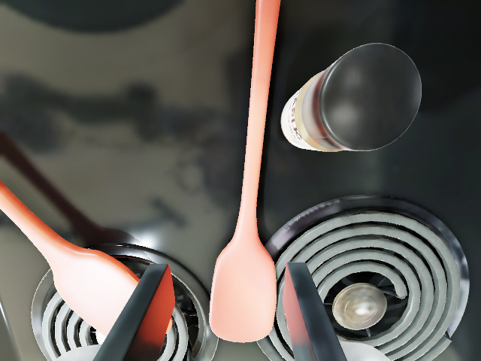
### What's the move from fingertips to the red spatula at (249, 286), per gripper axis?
Right by 1 centimeter, down by 8 centimeters and forward by 7 centimeters.

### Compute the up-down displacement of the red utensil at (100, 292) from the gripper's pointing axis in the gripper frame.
Down by 8 centimeters.

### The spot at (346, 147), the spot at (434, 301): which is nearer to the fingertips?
The spot at (346, 147).

